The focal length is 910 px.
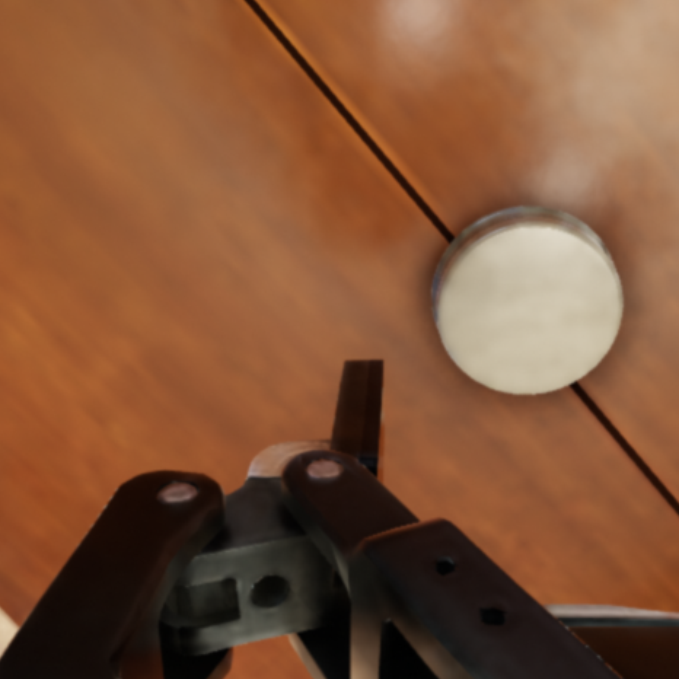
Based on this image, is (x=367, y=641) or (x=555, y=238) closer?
(x=367, y=641)

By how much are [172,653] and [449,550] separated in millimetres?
46

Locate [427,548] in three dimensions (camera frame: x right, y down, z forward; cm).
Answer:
(0.9, 2.2, 9.6)

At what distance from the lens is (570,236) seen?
0.20 meters

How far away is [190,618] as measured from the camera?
11.8 cm

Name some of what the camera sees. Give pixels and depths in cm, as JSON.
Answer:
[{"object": "metal lid", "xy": [531, 322], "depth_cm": 20.9}]

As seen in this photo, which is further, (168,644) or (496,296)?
(496,296)

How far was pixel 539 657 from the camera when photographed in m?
0.08

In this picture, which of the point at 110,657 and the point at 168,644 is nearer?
the point at 110,657

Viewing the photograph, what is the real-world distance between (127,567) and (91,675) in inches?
0.64

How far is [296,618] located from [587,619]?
4.1cm

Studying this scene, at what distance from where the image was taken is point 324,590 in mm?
121

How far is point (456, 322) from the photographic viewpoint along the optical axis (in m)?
0.21

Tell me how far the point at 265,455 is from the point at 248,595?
0.077 ft

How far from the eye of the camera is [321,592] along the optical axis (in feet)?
0.40

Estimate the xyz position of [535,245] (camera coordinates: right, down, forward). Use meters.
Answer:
(0.044, -0.021, 0.202)

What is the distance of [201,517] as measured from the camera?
11.1 centimetres

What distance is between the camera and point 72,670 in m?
0.09
